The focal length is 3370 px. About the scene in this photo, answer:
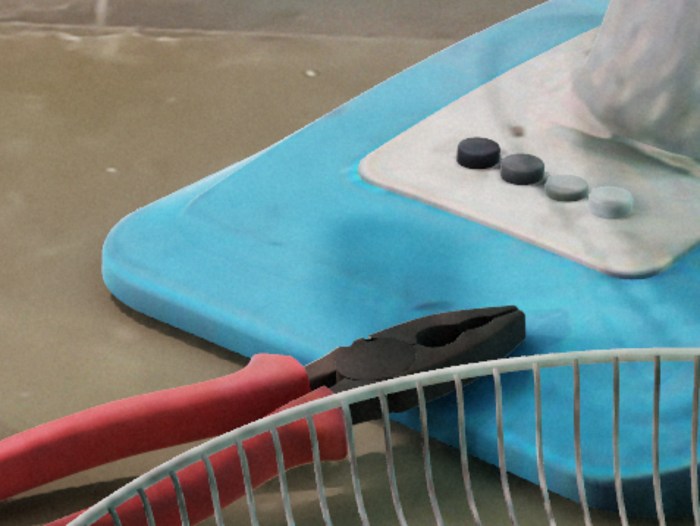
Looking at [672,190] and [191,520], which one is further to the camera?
[672,190]

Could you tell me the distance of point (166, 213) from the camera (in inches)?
41.07

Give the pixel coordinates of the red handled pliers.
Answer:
(335, 373)

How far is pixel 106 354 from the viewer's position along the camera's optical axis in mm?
1001

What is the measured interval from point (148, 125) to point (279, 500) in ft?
0.807

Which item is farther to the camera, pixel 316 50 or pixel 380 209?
pixel 316 50

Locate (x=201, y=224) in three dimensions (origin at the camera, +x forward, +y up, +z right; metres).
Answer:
(1.029, 0.012, -0.045)

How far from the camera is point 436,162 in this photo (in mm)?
1047

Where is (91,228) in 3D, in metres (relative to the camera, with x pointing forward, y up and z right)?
(1.074, 0.011, -0.082)

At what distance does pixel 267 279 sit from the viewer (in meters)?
1.004

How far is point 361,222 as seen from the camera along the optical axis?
3.351 feet

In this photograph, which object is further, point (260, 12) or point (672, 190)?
point (260, 12)

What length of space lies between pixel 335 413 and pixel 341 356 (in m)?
0.031

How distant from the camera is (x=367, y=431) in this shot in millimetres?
968

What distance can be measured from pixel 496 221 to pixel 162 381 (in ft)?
0.371

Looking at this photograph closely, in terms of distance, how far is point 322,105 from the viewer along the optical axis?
45.94 inches

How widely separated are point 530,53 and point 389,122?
0.233 ft

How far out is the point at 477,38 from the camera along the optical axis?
1.136 m
